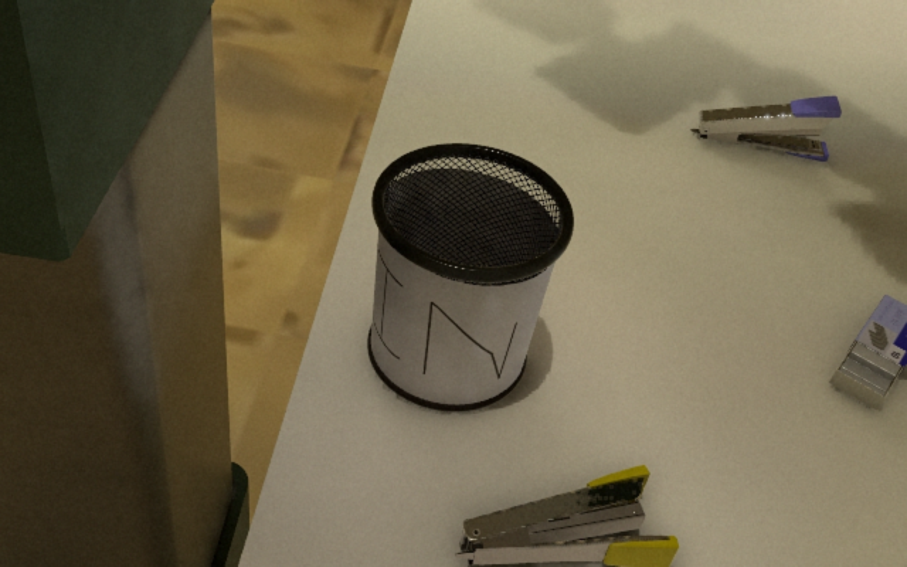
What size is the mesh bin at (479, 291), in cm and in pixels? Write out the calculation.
True size ≈ 12.8 cm
Edges: (466, 410), (474, 144)
Size in the image = sqrt((474 - 466)^2 + (410 - 144)^2) = 266 px
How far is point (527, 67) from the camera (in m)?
0.721
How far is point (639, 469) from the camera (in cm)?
44.3
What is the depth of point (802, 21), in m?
0.833
